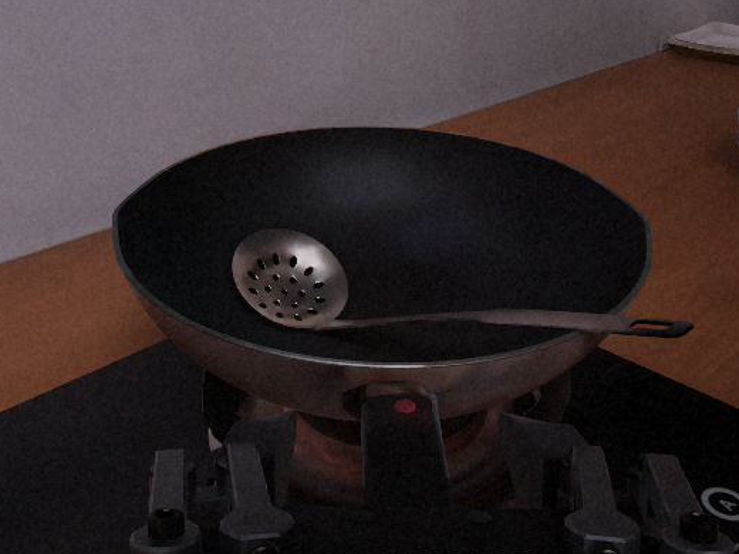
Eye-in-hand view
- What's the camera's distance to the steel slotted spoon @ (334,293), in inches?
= 19.5
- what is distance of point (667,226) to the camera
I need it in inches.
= 30.2
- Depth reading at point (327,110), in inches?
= 35.4
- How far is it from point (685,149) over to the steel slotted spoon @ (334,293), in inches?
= 25.5
